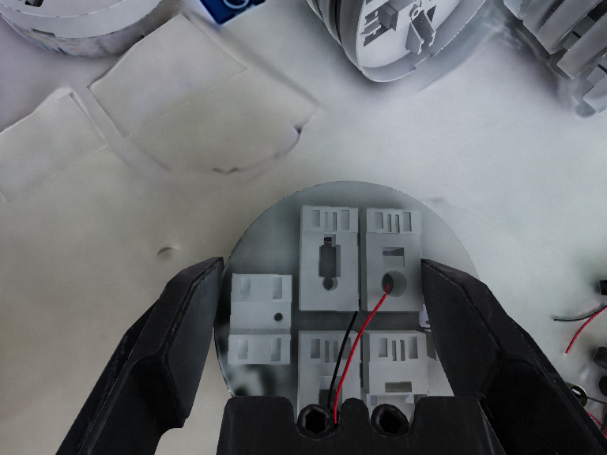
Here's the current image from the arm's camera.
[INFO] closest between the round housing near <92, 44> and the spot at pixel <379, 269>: the spot at pixel <379, 269>
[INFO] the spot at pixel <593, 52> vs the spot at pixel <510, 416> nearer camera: the spot at pixel <510, 416>
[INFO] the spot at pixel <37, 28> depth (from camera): 16 cm
